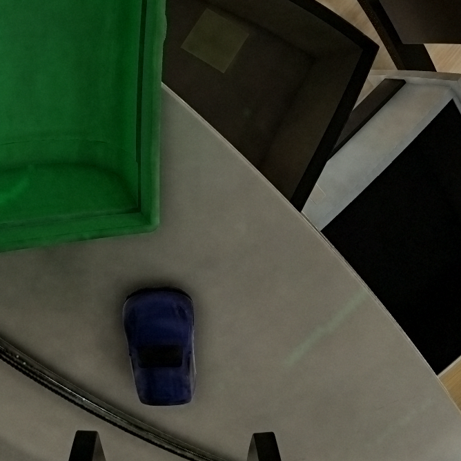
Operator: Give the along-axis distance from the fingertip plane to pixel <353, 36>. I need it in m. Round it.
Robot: 0.18 metres more.
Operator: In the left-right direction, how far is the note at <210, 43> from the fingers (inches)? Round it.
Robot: Just about 1 inch right.
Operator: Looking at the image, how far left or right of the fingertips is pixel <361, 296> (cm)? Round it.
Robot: It's 10 centimetres right.
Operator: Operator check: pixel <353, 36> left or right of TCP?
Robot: My answer: right.
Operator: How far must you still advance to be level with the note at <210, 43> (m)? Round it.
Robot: 0.27 metres or so.
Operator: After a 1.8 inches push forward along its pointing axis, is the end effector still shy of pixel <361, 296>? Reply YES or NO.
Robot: YES.
